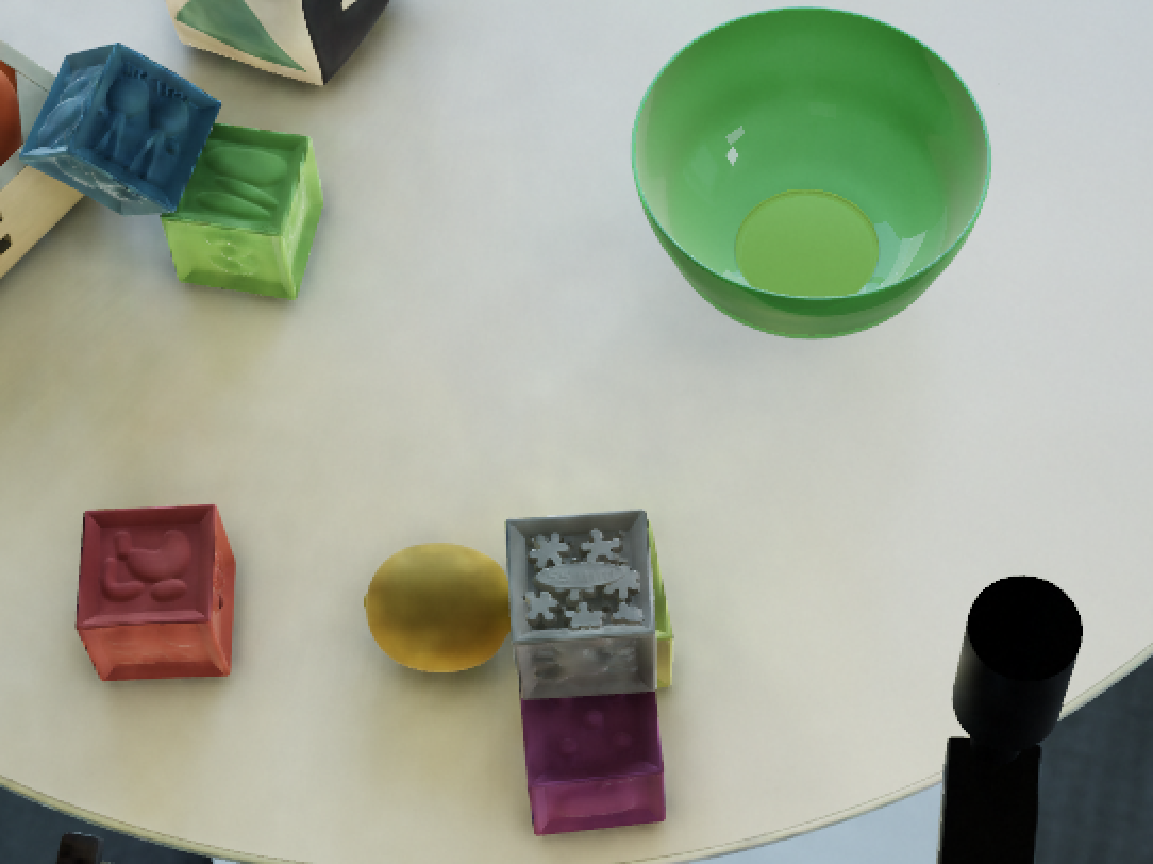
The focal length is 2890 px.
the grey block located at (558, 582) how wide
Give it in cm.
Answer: Probably around 5 centimeters.
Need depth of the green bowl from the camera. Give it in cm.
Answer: Looks like 132 centimeters.
